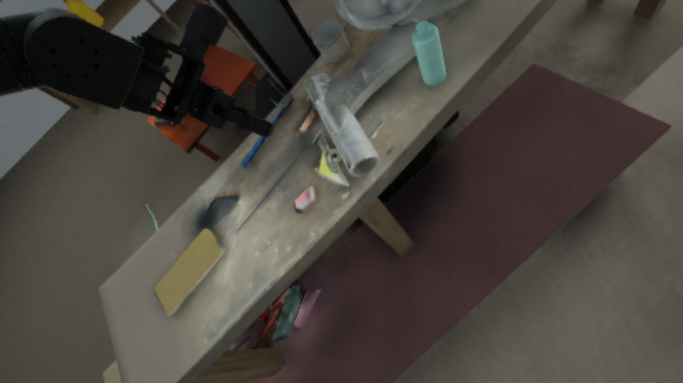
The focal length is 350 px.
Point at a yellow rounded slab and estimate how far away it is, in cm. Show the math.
Position in the image: (205, 250)
Endpoints: (161, 304), (217, 238)
Size in the image = √((217 − 161)² + (304 − 238)²) = 87 px
Physical size ≈ 15.3 cm
Distance from the camera = focal length × physical size ÷ size in the image = 350 × 15.3 ÷ 87 = 61.6 cm
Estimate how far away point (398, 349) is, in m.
0.85
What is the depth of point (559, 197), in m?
0.83
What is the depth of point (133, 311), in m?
0.66
